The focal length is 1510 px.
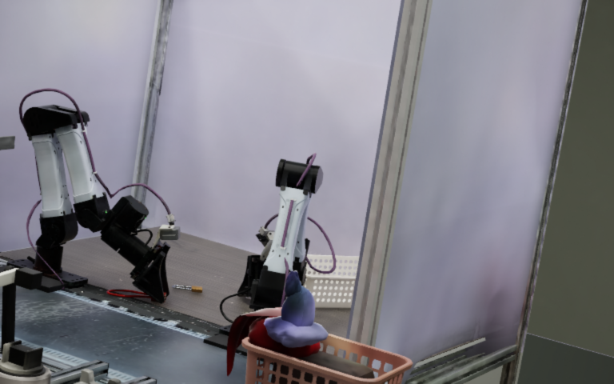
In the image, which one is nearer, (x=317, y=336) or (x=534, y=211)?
(x=317, y=336)

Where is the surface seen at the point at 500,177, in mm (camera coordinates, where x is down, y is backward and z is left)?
(-34, -3485, -448)

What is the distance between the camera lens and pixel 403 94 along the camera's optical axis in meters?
2.792

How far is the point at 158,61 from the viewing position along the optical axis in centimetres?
429.3

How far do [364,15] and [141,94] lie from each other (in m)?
0.726

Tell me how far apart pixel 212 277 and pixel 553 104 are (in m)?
0.962

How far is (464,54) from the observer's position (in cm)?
310.6

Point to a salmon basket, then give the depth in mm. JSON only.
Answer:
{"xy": [271, 356], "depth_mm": 2611}

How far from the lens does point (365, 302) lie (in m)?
2.880

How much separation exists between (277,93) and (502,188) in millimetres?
868

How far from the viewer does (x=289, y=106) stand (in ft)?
13.544

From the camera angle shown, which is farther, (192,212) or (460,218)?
(192,212)

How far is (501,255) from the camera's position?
11.895ft

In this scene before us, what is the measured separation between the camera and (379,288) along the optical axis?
2.883 meters

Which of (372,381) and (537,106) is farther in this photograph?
(537,106)

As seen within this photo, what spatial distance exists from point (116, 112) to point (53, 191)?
29.17 inches

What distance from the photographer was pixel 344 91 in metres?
4.042

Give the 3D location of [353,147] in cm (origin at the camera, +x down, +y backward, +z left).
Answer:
(-11.9, -404.3, -12.5)
